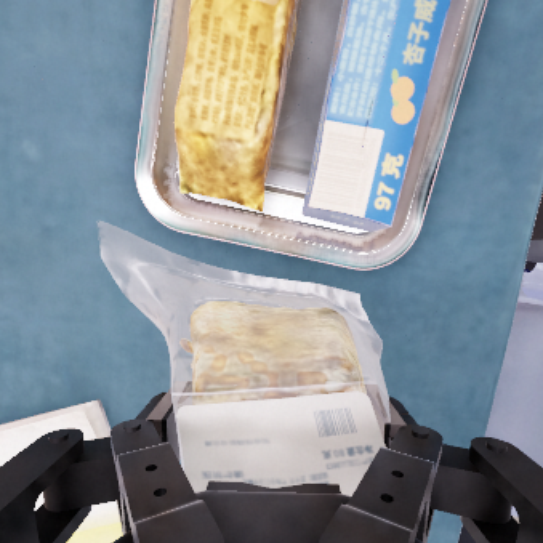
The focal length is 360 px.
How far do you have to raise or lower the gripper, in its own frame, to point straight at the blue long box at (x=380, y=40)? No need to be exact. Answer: Up: 16 centimeters.
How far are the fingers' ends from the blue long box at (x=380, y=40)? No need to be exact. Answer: 18 centimeters.
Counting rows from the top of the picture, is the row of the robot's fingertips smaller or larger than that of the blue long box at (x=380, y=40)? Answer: Larger.
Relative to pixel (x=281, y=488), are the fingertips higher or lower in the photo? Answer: Higher.
